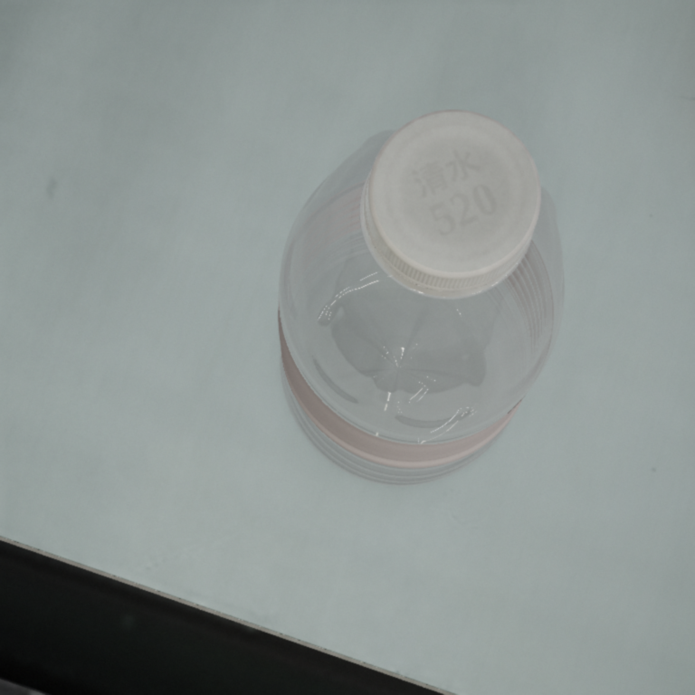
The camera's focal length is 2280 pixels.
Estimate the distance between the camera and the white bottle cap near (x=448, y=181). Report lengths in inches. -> 16.2 inches
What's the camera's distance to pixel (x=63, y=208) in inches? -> 25.3 inches
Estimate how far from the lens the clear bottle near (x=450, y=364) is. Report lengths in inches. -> 18.0 inches
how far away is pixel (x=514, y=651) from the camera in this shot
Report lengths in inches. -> 24.7 inches
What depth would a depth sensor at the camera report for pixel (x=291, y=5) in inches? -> 25.8 inches
